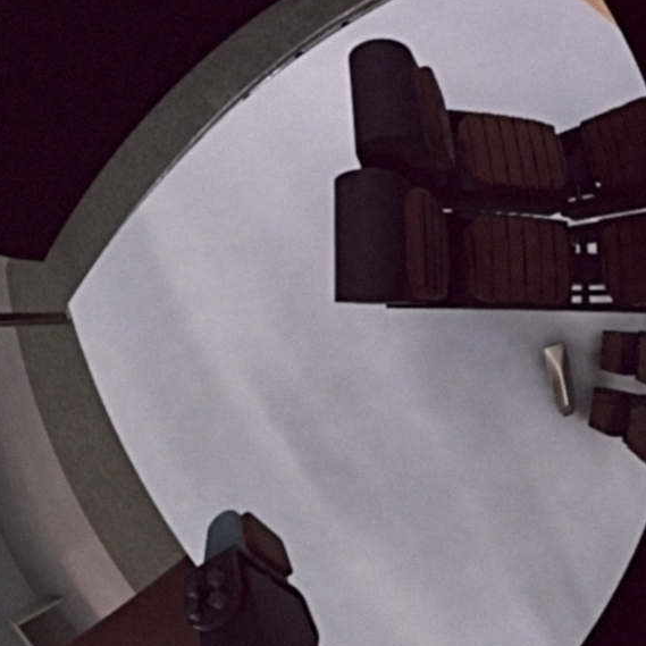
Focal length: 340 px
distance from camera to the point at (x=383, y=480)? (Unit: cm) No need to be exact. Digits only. 17
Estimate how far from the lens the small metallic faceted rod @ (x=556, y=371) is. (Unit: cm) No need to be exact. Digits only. 14
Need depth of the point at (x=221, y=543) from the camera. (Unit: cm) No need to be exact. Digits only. 8
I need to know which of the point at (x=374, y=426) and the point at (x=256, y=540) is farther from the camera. point at (x=374, y=426)
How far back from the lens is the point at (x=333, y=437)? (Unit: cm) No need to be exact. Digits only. 18
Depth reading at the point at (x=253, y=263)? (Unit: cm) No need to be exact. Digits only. 19
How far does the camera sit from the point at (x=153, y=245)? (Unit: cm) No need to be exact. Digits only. 22
